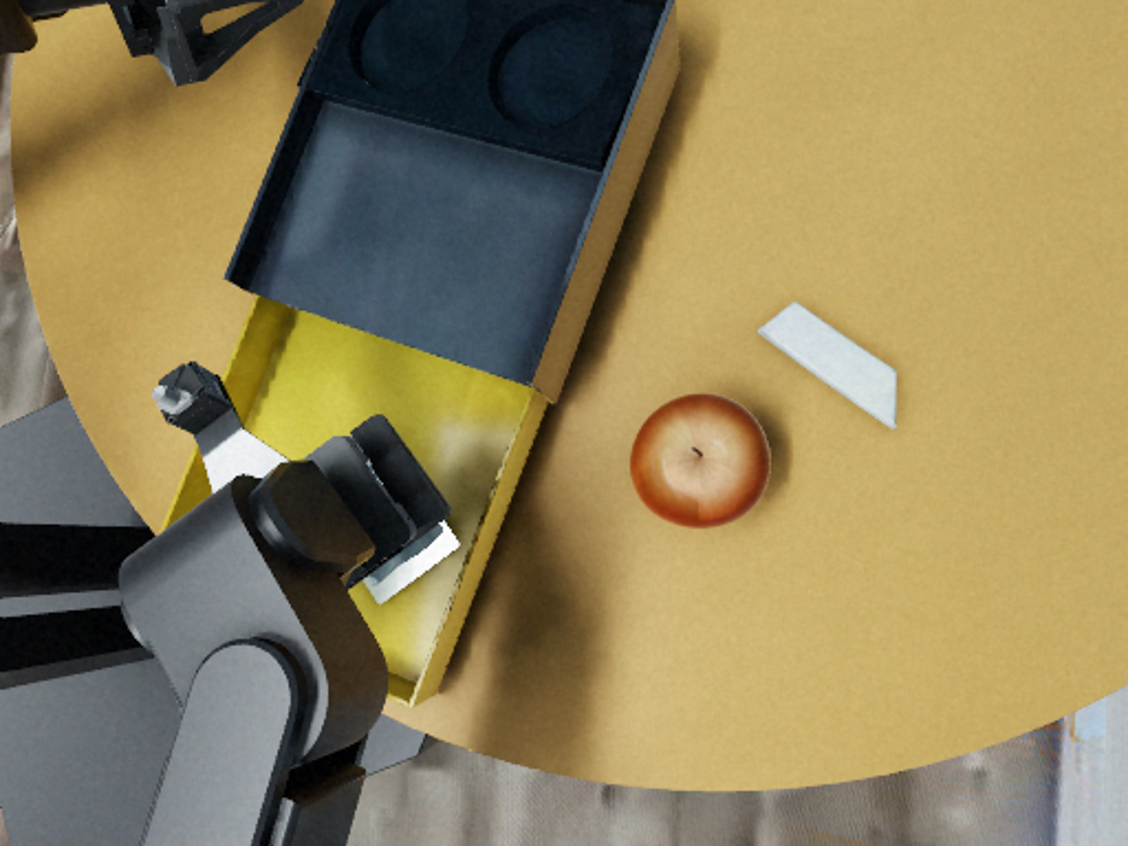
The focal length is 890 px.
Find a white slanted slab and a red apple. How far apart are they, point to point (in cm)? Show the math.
White slanted slab: pixel (816, 344), depth: about 55.6 cm
Red apple: pixel (684, 476), depth: about 49.5 cm
Offset across the image: about 12.0 cm
Depth offset = 55.6 - 49.5 = 6.1 cm
Total distance = sqrt(offset across the image^2 + depth offset^2) = sqrt(12.0^2 + 6.1^2) = 13.5 cm
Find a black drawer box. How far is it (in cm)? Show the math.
Pixel: (424, 111)
Edge pixels: (297, 86), (627, 208)
Apparent size = sqrt((627 - 297)^2 + (208 - 86)^2) = 352 px
Real size: about 21.8 cm
Depth = focal length * real size / apparent size = 890 * 21.8 / 352 = 55.1 cm
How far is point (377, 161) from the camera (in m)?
0.562
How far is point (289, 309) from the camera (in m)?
0.614
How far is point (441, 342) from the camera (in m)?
0.540
